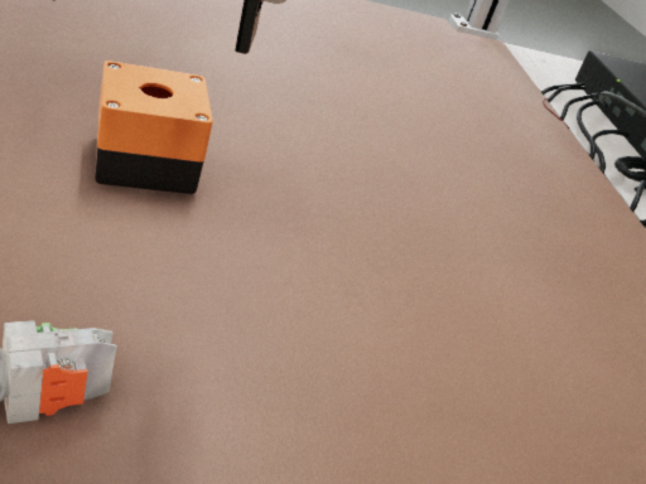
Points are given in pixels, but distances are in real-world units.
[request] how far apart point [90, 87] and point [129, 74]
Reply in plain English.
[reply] A string stretched from point [90, 87] to point [129, 74] would measure 11.7 cm.
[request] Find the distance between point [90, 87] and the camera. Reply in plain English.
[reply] From where the picture was taken, point [90, 87] is about 64.5 cm away.
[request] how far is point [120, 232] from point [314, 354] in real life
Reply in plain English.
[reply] The estimated distance from point [120, 232] to point [314, 354] is 15.3 cm.
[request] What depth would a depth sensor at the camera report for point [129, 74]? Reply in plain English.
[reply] From the viewpoint of this photo, point [129, 74] is 54.4 cm away.
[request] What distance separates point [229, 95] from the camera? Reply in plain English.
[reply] The camera is separated from point [229, 95] by 70.4 cm.
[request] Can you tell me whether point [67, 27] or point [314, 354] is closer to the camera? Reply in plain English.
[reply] The nearer to the camera, of point [67, 27] and point [314, 354], is point [314, 354].
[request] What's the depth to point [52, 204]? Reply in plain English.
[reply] Point [52, 204] has a depth from the camera of 50.2 cm.
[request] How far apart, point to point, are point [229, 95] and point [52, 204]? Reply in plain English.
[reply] The segment joining point [229, 95] and point [52, 204] has a length of 24.8 cm.
